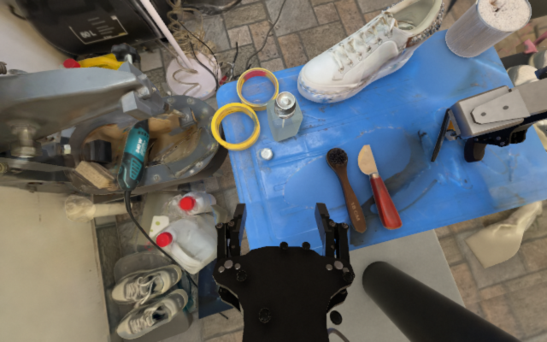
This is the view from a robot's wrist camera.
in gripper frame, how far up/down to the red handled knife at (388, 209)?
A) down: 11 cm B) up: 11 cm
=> A)
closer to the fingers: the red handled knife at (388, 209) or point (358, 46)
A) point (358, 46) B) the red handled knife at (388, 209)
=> B)
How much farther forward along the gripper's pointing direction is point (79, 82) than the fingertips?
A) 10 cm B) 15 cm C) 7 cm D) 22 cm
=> B)
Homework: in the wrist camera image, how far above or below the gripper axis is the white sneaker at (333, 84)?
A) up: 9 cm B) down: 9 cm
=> A)
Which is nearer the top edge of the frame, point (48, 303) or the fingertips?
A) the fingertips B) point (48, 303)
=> A)
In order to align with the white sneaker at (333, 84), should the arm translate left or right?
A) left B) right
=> B)
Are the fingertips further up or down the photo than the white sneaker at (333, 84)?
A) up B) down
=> B)
